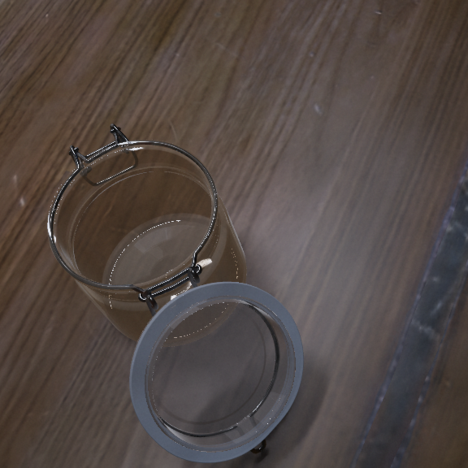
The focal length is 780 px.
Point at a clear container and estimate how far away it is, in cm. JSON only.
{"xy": [132, 253], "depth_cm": 42.7}
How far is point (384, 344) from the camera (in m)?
0.39
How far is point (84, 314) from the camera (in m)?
0.42
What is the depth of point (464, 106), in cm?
45.6
